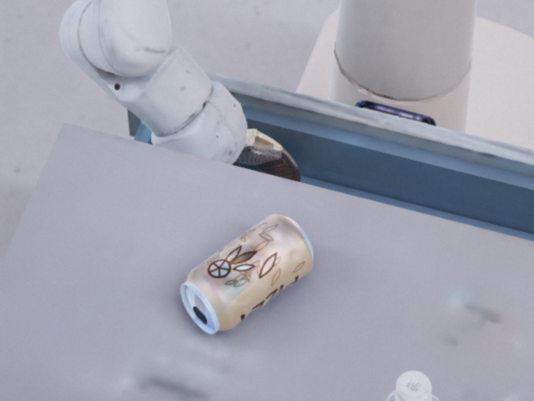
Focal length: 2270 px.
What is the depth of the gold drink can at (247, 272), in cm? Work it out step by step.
Actual size ≈ 12.9 cm
Edges: (189, 315), (304, 232)
Size in the image = √((304 - 189)² + (315 - 232)²) = 142 px
Distance = focal length · actual size / size in the image = 2270 · 12.9 / 142 = 206.2 cm
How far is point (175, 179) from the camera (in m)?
2.164
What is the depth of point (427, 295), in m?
2.097
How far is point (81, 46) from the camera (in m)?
2.232
